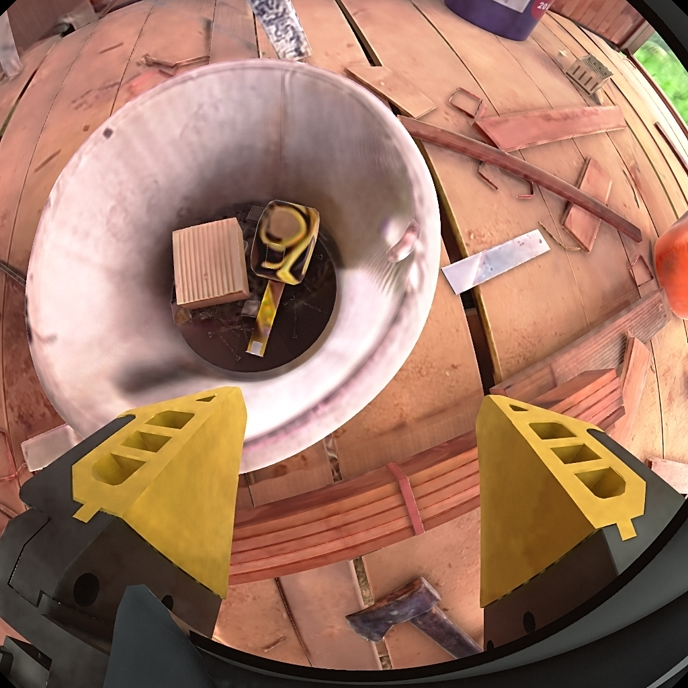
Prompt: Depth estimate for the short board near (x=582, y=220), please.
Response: ~432 millimetres.

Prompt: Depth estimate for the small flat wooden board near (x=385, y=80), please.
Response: ~431 millimetres.

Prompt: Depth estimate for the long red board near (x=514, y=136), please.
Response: ~433 millimetres.

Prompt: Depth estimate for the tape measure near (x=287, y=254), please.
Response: ~289 millimetres.

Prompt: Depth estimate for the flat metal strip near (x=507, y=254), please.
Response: ~405 millimetres.

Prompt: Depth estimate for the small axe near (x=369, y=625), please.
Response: ~310 millimetres.

